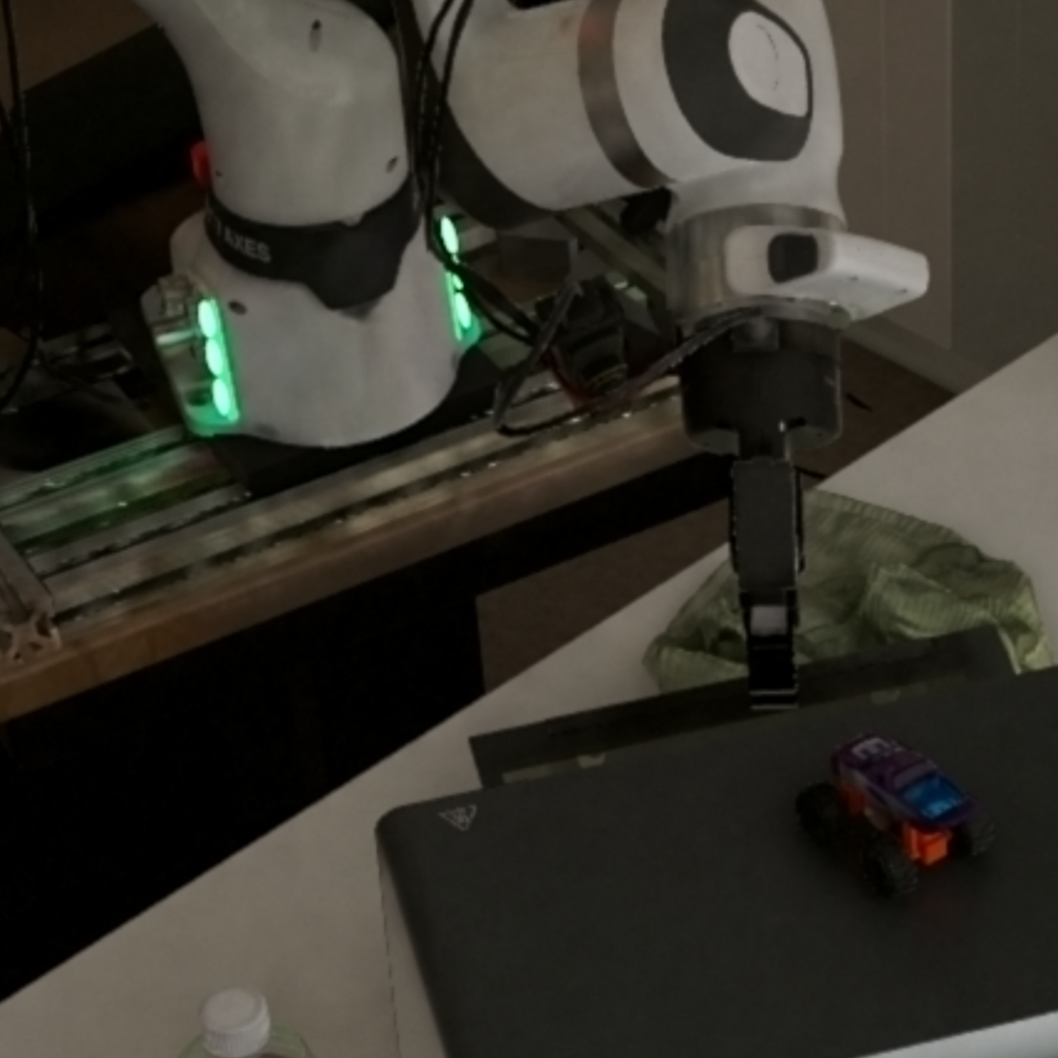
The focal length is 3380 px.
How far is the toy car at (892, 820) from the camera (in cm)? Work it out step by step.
Physical span ≈ 4.9 cm
Edge pixels: (860, 860), (935, 768)
Span in the image = √((935 − 860)² + (860 − 768)²) = 119 px
Depth = focal length × physical span ÷ span in the image = 3380 × 4.9 ÷ 119 = 139.2 cm
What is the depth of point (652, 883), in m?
1.39
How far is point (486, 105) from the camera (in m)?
1.57
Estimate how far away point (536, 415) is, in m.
1.97
